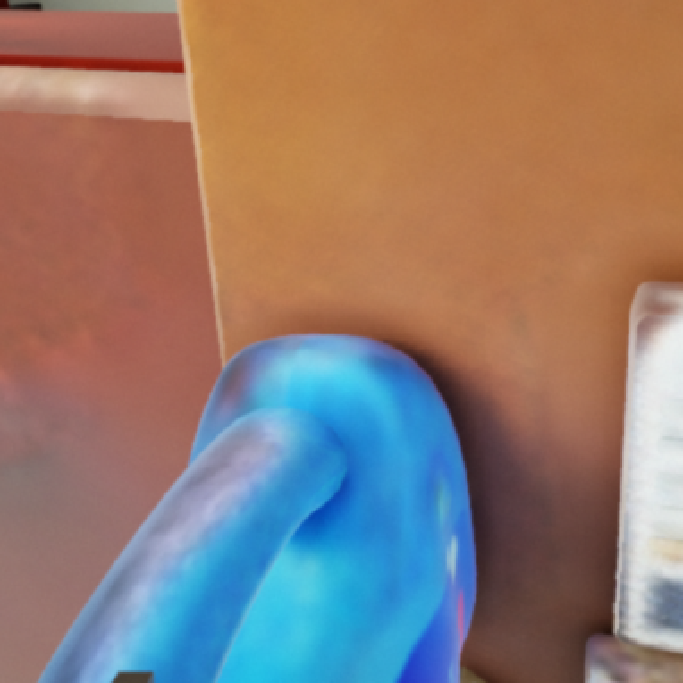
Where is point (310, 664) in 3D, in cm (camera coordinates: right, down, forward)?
(-0.6, 7.3, 16.6)

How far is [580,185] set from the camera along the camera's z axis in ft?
0.53

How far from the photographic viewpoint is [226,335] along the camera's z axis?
0.23 m

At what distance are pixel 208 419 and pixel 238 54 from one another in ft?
0.33

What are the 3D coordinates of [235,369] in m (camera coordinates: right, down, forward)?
(-0.030, 0.007, 0.196)

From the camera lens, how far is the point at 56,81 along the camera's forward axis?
0.27m

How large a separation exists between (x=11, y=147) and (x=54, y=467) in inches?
7.53

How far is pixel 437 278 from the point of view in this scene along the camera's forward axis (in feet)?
0.62

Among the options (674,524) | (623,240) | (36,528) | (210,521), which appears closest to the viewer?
(210,521)

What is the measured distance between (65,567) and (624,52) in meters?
0.45

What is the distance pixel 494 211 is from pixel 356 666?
0.382ft

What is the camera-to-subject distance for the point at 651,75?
0.465 ft

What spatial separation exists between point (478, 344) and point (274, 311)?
6.6cm

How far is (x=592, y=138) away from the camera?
0.15 m

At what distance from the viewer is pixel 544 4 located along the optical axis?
5.57 inches

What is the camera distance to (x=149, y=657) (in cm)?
12.5

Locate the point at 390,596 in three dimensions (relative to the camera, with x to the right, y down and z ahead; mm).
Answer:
(13, 63, 177)

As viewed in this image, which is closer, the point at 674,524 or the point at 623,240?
the point at 623,240

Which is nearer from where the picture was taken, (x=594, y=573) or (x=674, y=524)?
(x=674, y=524)

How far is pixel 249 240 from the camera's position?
0.676 feet

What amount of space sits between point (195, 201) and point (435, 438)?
0.478 feet

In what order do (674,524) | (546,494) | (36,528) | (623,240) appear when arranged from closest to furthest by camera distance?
(623,240) → (674,524) → (546,494) → (36,528)

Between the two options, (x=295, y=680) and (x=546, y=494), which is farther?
(x=546, y=494)
